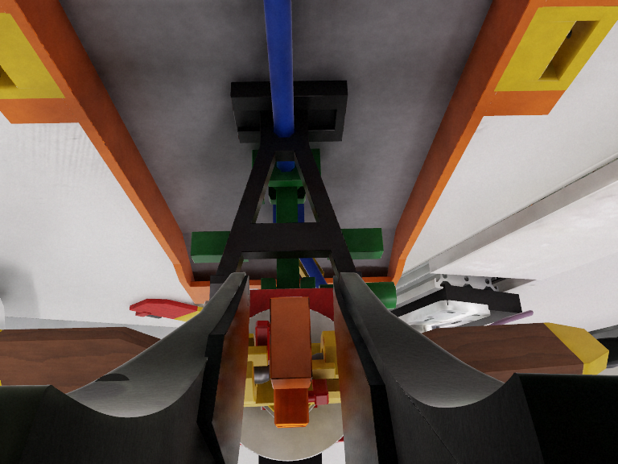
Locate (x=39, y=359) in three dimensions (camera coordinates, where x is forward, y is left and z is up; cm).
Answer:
(16.1, 8.3, -3.9)

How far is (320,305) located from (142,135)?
149mm

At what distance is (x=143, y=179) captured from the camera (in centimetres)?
31.4

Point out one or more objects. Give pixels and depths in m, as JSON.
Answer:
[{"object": "trestle", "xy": [319, 242], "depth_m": 0.236}, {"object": "rudder", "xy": [184, 309], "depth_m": 0.642}, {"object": "blue rod", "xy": [282, 80], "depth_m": 0.220}, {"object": "orange rod", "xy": [290, 333], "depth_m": 0.128}]

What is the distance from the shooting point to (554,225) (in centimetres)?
44.6

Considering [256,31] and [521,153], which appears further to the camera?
[521,153]

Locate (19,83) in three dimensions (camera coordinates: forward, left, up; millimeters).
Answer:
(209, 116, 59)

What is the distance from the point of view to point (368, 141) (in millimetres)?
303

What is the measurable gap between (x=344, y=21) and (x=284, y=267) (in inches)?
4.93

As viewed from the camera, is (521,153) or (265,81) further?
(521,153)

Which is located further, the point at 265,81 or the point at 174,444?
the point at 265,81

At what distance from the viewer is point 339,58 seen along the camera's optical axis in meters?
0.24

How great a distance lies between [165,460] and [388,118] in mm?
246

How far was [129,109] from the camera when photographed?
0.883 feet

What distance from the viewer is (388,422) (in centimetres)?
8.0

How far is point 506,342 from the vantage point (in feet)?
0.57

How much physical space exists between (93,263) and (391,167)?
0.32 m

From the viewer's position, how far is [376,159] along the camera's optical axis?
1.056 ft
